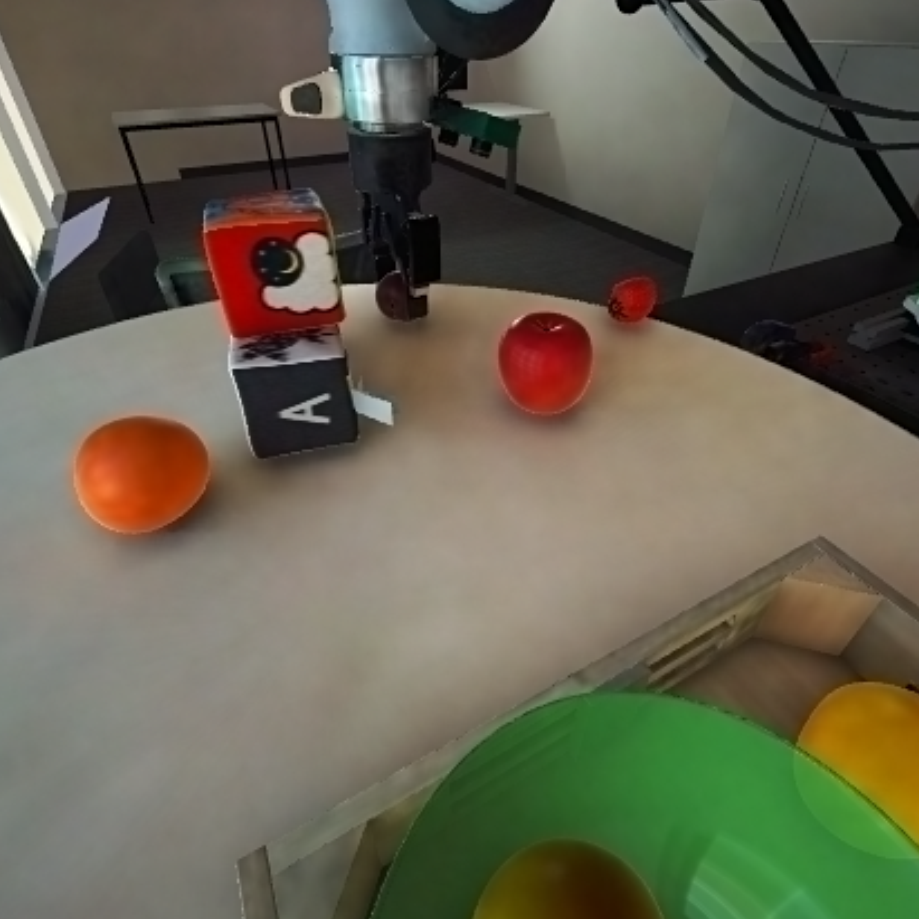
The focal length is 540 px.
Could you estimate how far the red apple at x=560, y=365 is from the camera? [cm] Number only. 39.6
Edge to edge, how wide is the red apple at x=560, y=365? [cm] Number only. 7.1
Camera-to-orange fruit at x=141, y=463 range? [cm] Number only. 30.3
